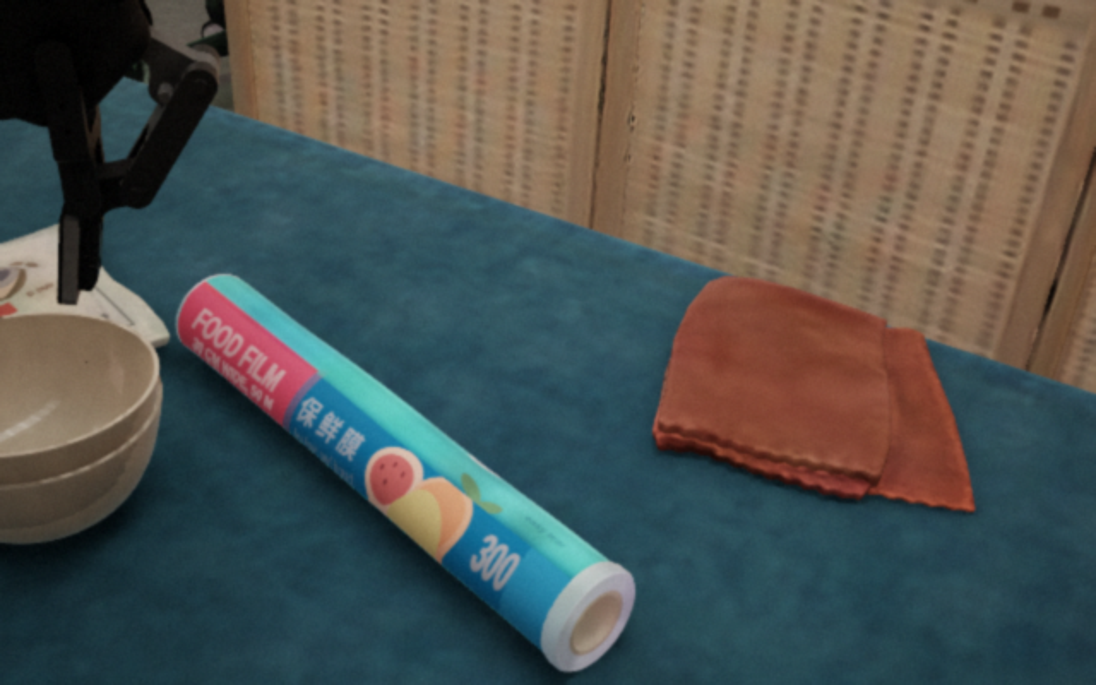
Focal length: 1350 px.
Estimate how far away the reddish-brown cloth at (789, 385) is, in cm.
72.7
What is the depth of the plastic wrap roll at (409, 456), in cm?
62.8
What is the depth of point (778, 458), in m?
0.69
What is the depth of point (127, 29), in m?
0.45
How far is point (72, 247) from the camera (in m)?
0.49
